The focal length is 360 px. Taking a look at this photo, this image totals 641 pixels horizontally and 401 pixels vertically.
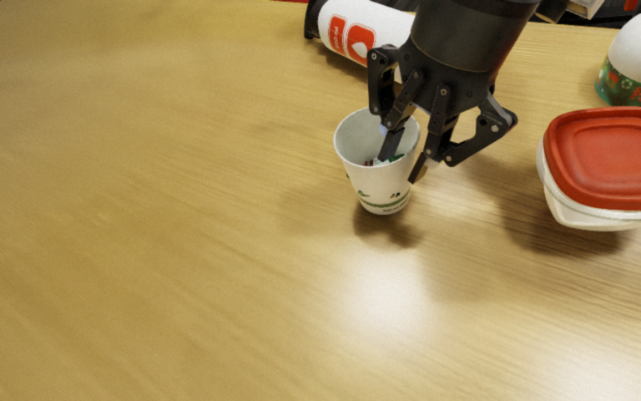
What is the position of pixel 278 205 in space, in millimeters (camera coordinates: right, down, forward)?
(-56, 7, 488)

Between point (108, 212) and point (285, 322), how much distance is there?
1.132 ft

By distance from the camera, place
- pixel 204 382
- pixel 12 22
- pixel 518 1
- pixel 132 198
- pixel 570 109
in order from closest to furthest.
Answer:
pixel 518 1
pixel 204 382
pixel 570 109
pixel 132 198
pixel 12 22

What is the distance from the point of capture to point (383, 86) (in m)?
0.337

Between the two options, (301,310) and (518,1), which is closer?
(518,1)

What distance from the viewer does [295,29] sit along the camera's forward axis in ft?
2.419

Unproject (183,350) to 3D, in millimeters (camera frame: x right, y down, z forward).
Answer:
(-151, 165, 402)

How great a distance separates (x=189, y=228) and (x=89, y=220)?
17.8 cm

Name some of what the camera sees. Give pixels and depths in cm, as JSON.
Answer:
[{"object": "clear food container", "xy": [561, 208], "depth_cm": 35.5}]

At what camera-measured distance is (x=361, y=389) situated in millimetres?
341

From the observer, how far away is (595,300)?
1.117 ft

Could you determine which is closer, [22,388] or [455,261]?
[455,261]

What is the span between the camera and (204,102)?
664 mm

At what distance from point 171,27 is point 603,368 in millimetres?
989

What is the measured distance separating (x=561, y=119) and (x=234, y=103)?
488 mm

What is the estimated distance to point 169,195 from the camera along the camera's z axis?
0.545 m

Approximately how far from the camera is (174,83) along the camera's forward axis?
2.368 feet

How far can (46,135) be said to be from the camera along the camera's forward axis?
718 mm
